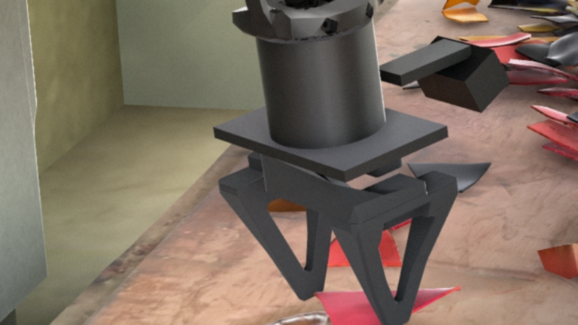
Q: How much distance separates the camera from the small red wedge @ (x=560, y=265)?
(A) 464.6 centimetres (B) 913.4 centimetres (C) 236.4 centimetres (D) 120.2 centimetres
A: D
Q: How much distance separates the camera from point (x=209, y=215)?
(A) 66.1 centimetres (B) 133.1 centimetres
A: B
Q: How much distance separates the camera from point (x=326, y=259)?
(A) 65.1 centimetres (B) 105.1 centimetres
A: B
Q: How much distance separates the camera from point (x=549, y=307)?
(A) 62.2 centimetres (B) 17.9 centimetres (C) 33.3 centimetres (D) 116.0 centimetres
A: D
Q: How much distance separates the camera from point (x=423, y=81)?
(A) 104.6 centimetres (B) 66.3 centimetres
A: A
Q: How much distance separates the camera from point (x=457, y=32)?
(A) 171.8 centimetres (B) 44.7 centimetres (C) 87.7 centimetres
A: A
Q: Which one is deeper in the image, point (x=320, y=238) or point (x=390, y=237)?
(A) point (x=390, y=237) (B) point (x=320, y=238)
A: A
